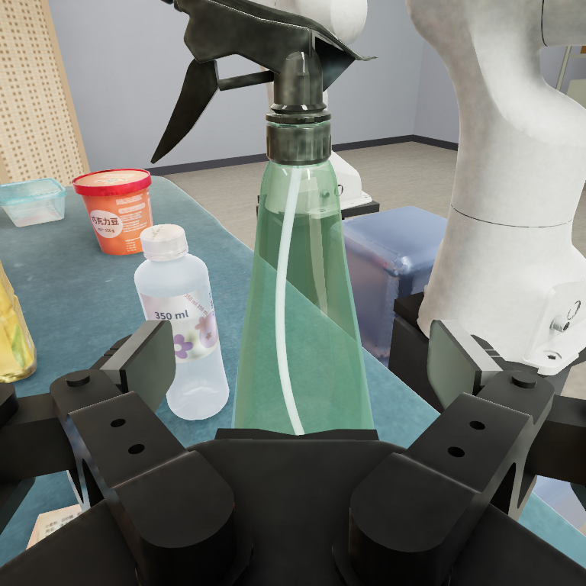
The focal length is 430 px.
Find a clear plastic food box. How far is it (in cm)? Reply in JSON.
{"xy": [29, 217], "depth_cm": 82.2}
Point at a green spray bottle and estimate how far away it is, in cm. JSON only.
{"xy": [296, 307], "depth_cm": 20.1}
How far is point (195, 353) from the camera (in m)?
0.344
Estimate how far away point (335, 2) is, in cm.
62.9
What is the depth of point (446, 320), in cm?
13.3
